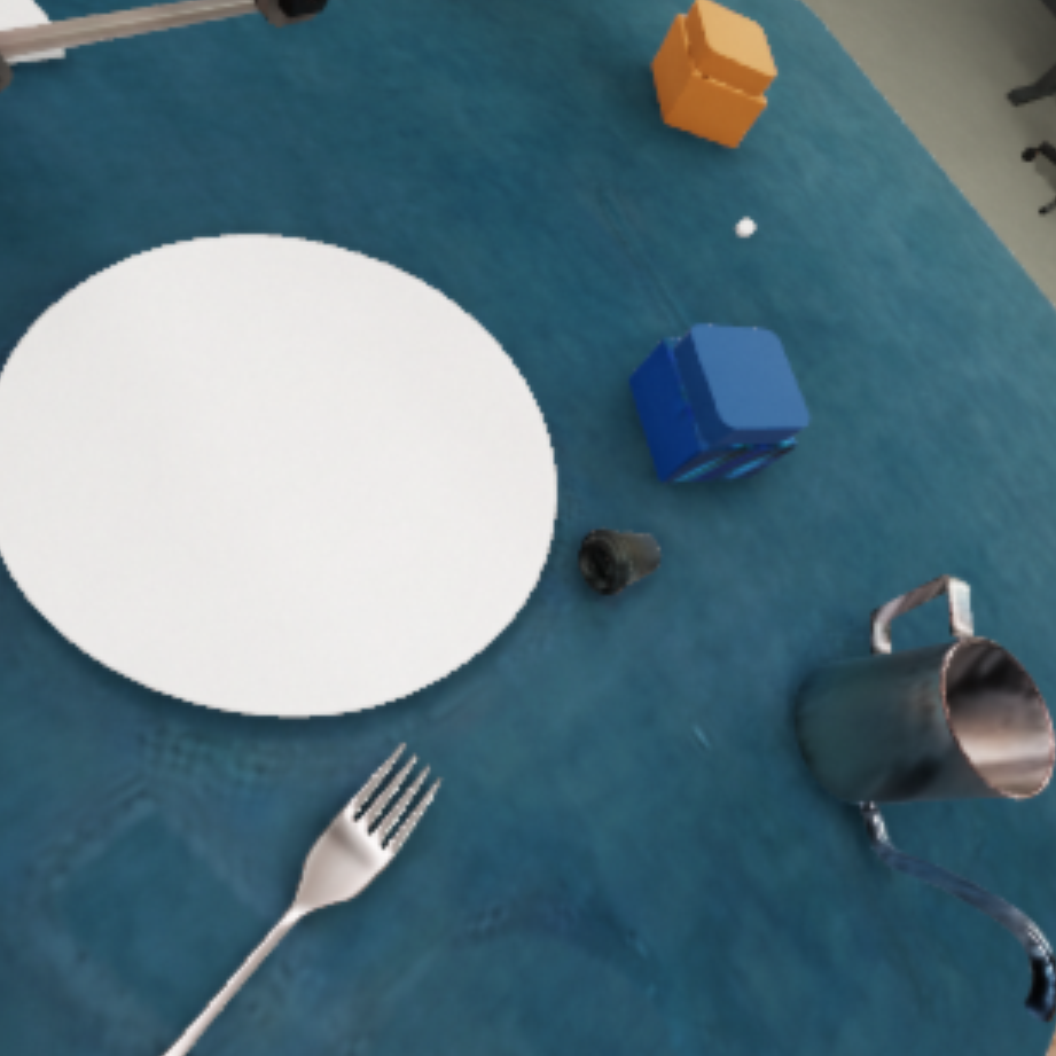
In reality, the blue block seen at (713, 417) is 8.1cm wide.
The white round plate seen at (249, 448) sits 26.0cm from the camera.
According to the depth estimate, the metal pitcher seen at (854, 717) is 28.5cm from the camera.
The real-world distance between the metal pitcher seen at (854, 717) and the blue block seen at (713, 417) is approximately 15.0cm.
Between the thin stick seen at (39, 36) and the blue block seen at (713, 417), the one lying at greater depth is the blue block.
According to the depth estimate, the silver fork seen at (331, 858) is 20.9cm from the camera.
